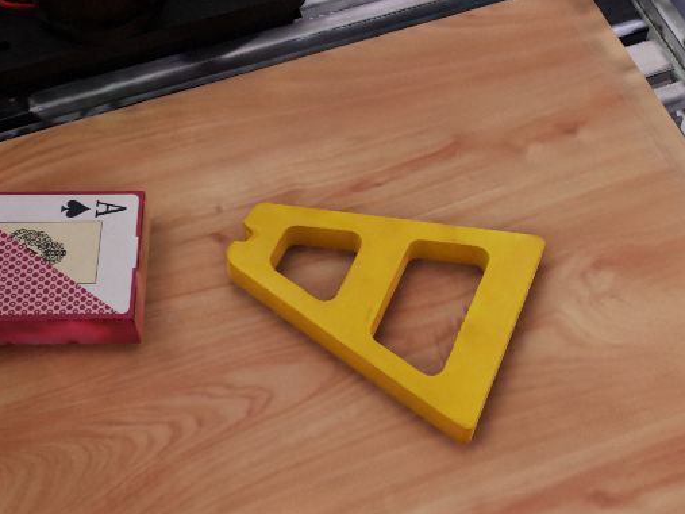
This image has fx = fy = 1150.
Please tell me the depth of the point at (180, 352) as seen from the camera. It's 48.5 cm away.
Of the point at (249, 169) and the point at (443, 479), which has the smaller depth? The point at (443, 479) is nearer.
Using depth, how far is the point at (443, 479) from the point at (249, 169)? 17.3 cm or so.
